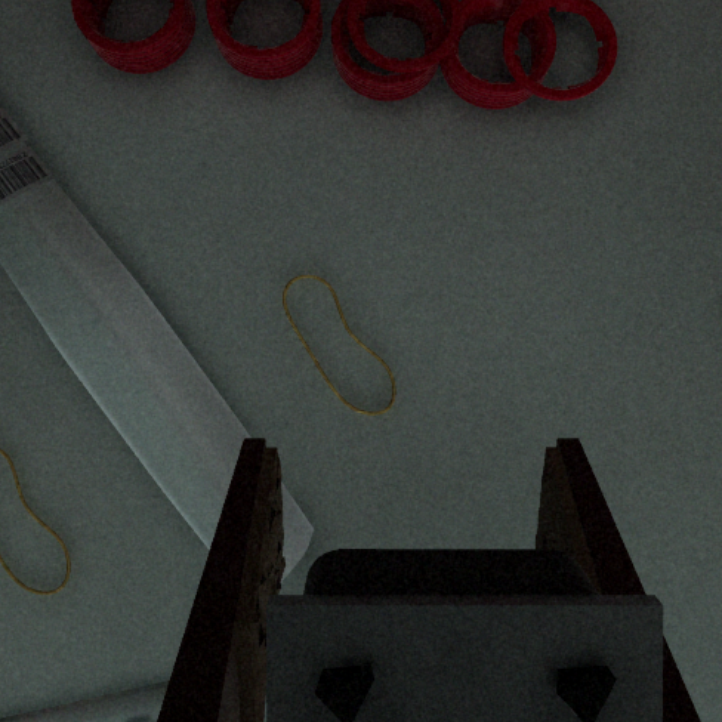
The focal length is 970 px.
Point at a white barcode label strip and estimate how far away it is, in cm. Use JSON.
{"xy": [193, 451], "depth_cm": 32.5}
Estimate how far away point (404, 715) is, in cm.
6.6
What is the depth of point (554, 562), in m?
0.079
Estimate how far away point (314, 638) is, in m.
0.066
